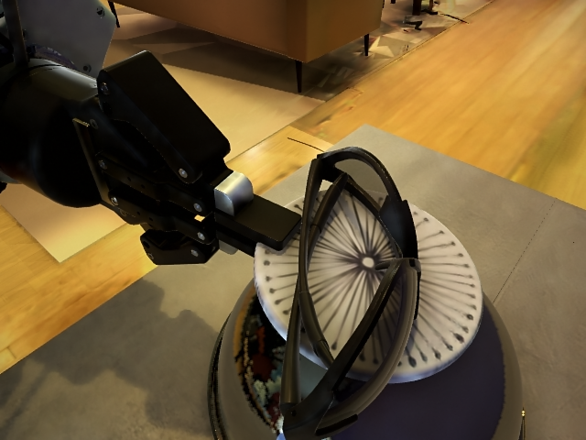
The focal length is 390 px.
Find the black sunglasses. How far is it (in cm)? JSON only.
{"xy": [364, 349], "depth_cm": 11.6}
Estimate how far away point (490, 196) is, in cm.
38.4
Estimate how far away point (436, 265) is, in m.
0.181
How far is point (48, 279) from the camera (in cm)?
128.4
